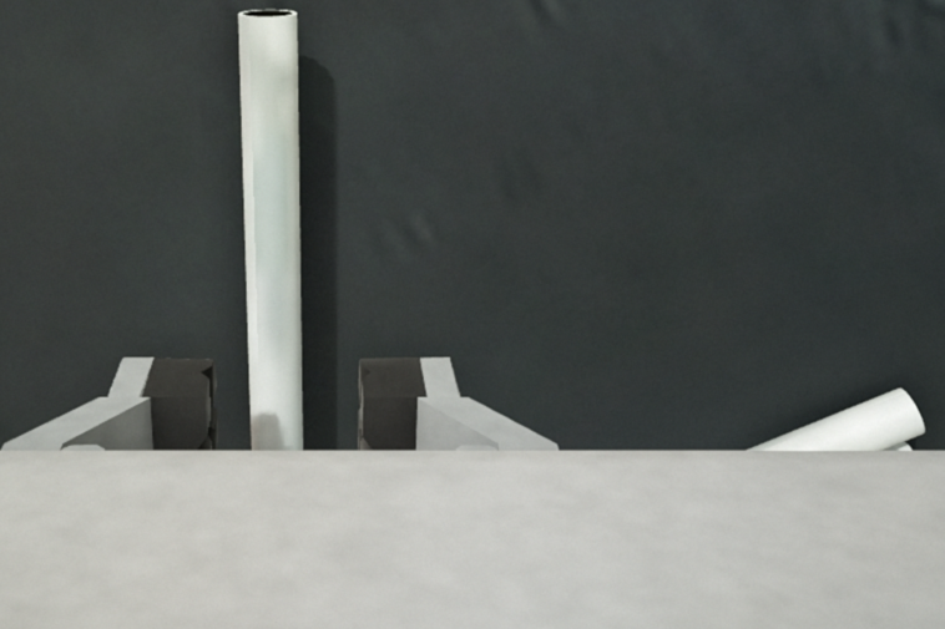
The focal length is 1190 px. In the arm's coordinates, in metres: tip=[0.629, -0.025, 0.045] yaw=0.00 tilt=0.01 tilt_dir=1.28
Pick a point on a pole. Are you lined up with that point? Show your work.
Pole: at (276, 318)
Going straight down, the gripper lands at: (290, 351)
Error right in the image ≈ -0.002 m
Error up in the image ≈ 0.007 m
Image right, in the arm's axes = (cos(yaw), sin(yaw)) = (cos(0.00), sin(0.00)) = (1.000, 0.000)
Image up, in the arm's axes = (-sin(yaw), cos(yaw)) = (0.000, 1.000)
Move = error right × image right + error up × image up = -0.002 × (1.000, 0.000) + 0.007 × (0.000, 1.000) = (-0.002, 0.007) m
Goal = tip + move = (0.629, -0.025) + (-0.002, 0.007) = (0.627, -0.018) m
Distance to move = √((-0.002)² + 0.007²) = 0.007 m
Lined up (within 0.02 m)? 0.007 < 0.02, so yes
